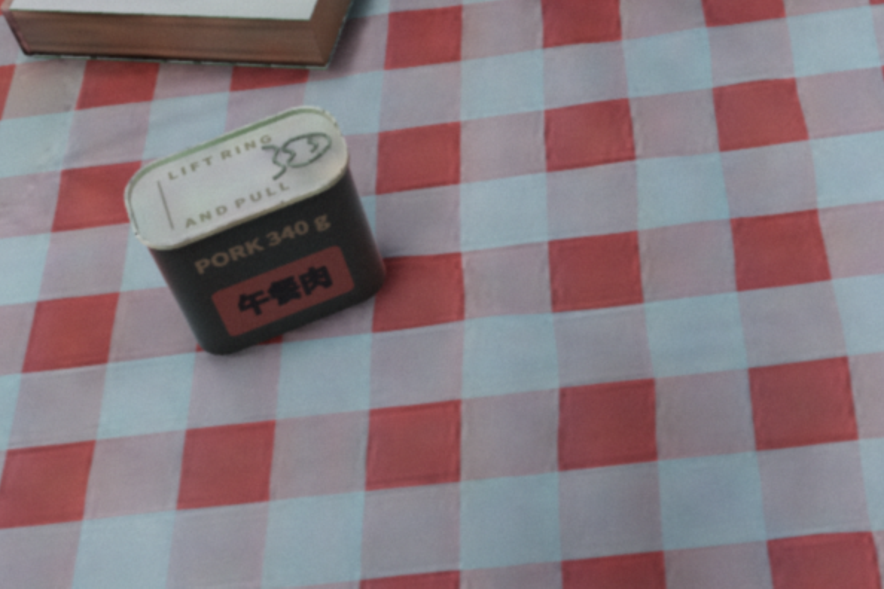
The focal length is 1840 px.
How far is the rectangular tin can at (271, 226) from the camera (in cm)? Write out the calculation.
Real size ≈ 8.9 cm
Opposite edges: (159, 270), (358, 193)
Size in the image = √((358 − 159)² + (270 − 193)²) = 213 px
Distance from the camera = focal length × real size ÷ size in the image = 1840 × 8.9 ÷ 213 = 76.9 cm
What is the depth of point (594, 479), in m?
0.742
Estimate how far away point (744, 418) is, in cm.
74.9
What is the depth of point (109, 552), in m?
0.759
